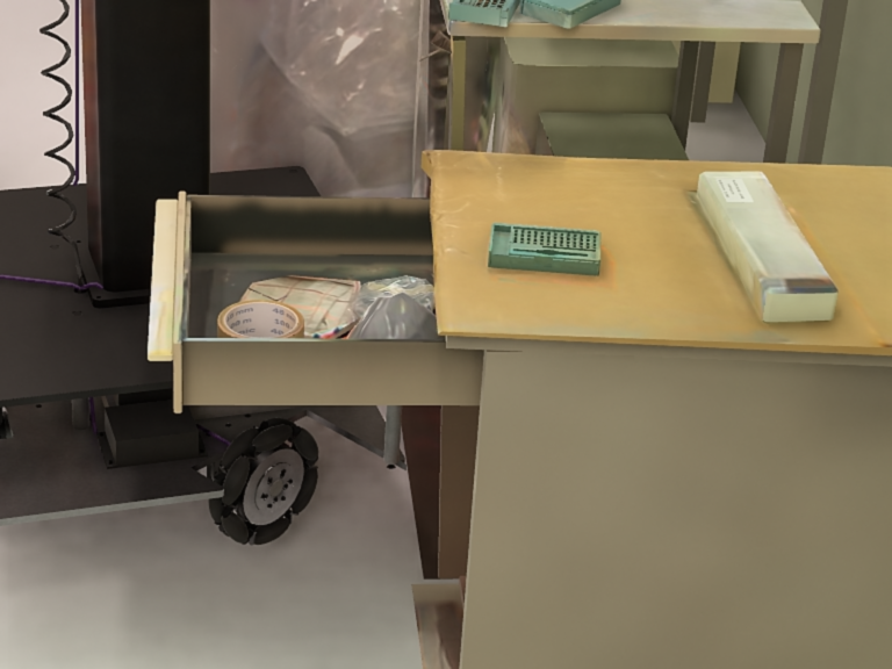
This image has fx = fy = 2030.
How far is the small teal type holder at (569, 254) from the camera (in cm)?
215.7
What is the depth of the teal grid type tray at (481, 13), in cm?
243.0
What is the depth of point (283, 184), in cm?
294.9
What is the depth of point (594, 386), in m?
2.103
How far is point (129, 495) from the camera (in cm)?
253.4
